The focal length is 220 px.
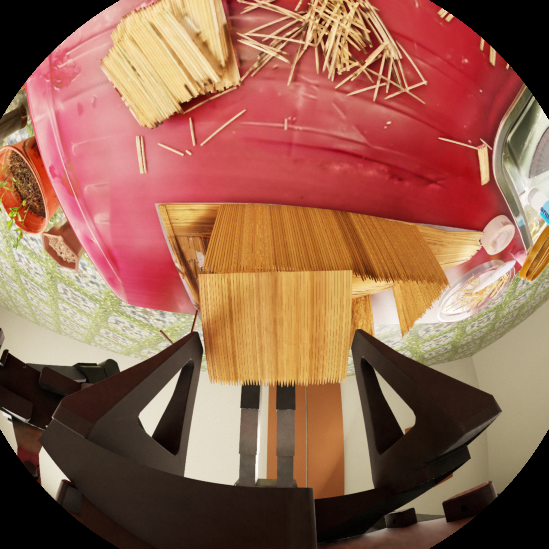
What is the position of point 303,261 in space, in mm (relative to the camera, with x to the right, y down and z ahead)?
(15, -7, 114)

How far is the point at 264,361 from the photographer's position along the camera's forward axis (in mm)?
109

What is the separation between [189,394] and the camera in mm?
86

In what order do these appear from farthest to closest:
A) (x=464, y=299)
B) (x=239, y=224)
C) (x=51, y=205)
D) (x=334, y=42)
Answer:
(x=51, y=205)
(x=464, y=299)
(x=239, y=224)
(x=334, y=42)

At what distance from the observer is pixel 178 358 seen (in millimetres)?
80

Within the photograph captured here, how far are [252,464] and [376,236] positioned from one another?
22.65 inches

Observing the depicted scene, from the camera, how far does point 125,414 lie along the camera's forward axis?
0.043m

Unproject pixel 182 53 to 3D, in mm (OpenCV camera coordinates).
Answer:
(-44, -105, 57)

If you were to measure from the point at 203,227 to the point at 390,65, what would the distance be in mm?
173

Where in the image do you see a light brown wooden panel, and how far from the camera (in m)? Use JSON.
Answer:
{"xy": [287, 333], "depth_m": 0.107}

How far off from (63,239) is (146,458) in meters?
0.960

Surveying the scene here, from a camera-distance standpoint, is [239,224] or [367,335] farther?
[239,224]

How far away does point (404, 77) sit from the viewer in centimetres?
7.0

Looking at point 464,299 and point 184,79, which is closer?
point 184,79

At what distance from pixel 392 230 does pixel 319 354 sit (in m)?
0.106

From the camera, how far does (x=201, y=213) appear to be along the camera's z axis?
0.154 metres

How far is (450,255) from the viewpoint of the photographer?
17.8 centimetres

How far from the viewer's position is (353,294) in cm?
23.2
